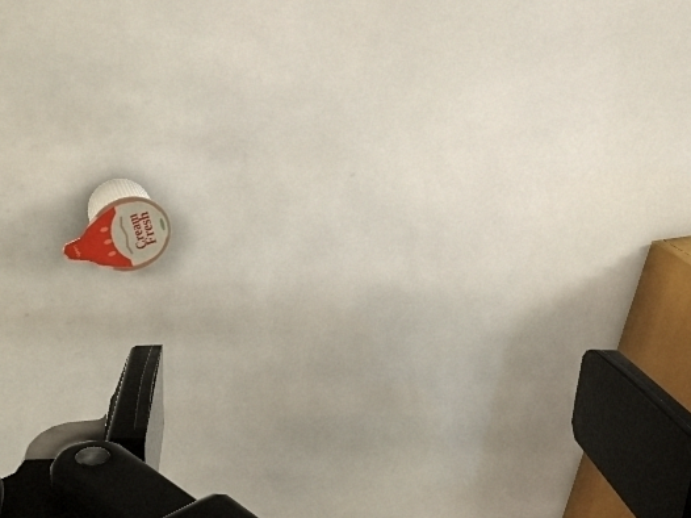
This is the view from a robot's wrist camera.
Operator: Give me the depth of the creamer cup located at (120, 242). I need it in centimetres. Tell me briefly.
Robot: Roughly 31.8 centimeters from the viewpoint.
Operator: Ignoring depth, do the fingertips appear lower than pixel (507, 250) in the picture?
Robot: Yes.
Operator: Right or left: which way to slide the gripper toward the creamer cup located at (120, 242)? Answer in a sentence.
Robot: It's left for the creamer cup located at (120, 242).
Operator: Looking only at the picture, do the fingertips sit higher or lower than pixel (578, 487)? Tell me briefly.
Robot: In the picture, the fingertips appear higher than pixel (578, 487).
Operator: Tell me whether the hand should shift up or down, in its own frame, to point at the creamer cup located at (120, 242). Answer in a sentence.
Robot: Shift down.
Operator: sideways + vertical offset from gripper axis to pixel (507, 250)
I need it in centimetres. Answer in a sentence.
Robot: The gripper should go 12.8 centimeters right and 5.6 centimeters down.
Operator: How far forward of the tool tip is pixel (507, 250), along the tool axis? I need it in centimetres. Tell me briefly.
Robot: 25.1 centimeters more.
